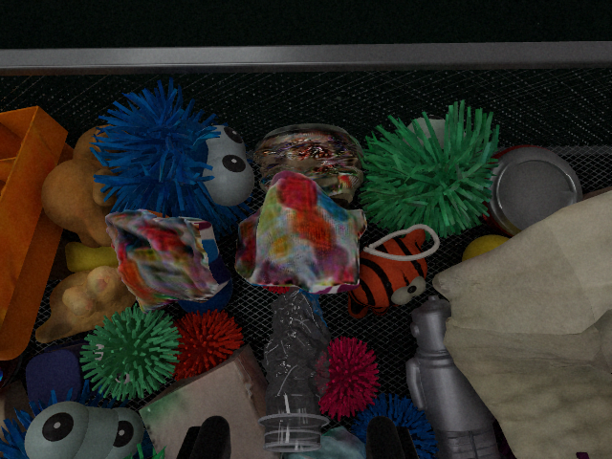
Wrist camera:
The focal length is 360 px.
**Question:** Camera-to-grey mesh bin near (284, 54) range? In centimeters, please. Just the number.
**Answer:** 16.6

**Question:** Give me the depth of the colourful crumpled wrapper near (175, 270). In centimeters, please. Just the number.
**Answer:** 15.8

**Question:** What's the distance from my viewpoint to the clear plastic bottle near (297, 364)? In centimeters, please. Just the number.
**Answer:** 15.9

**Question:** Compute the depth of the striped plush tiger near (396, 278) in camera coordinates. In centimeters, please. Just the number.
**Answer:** 16.5

